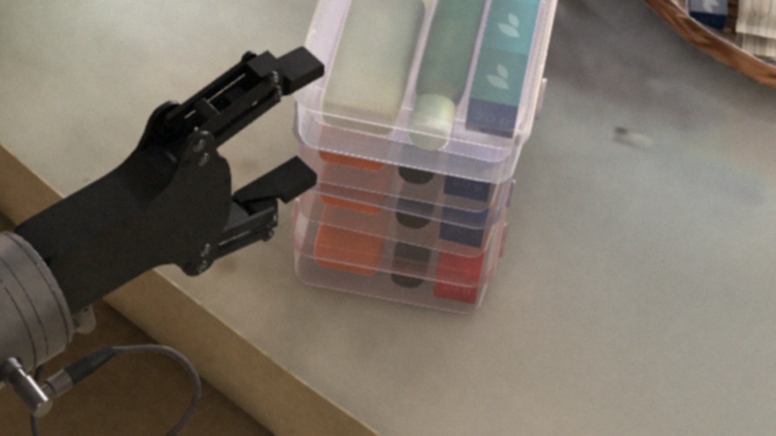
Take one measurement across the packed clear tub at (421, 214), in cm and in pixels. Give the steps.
Physical span ≈ 10.1 cm
Opposite edges: (312, 221), (500, 216)
Span in pixels = √((500 − 312)² + (221 − 216)²) = 188 px
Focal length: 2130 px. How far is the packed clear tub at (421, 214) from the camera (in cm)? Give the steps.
Depth = focal length × physical span ÷ span in pixels = 2130 × 10.1 ÷ 188 = 114.4 cm
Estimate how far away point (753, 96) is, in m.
1.240
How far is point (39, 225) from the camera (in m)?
0.885
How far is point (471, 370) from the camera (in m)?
1.102
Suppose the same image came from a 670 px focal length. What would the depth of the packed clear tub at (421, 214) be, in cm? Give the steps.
Depth = focal length × physical span ÷ span in pixels = 670 × 10.1 ÷ 188 = 36.0 cm
